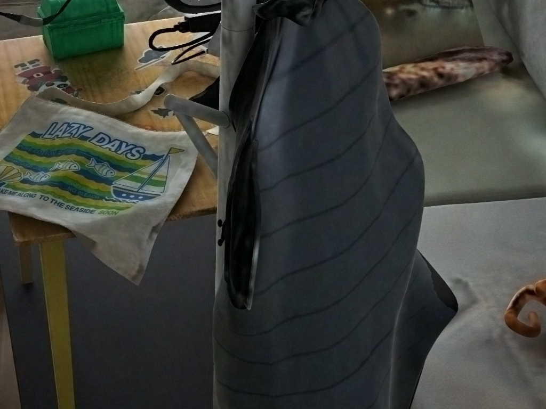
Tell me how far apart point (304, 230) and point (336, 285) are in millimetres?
89

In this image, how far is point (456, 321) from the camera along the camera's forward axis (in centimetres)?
239.2

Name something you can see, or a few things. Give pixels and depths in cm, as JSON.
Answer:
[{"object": "cream tote bag", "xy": [136, 183], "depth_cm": 186.0}, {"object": "mottled cushion", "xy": [472, 60], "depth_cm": 310.2}]

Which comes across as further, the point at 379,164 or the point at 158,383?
the point at 158,383

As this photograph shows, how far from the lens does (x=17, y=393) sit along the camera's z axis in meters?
2.842

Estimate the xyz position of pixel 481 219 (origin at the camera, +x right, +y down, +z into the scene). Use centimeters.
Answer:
(44.9, 3.2, 267.1)

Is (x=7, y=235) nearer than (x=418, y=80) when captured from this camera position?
Yes

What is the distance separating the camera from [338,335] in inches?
58.09

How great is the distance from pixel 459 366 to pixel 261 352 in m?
0.938

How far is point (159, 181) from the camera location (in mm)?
1862

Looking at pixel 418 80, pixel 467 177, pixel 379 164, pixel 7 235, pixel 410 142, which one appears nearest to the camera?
pixel 379 164

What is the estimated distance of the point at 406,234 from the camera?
157.6cm

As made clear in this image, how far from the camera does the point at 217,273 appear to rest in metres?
1.586

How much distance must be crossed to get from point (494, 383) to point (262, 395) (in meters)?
0.877

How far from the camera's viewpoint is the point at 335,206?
1.404m

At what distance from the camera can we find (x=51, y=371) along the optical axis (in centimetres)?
228.8

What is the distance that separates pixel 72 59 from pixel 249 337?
3.023 feet

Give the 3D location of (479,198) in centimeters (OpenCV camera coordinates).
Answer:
(46.0, -1.2, 275.6)
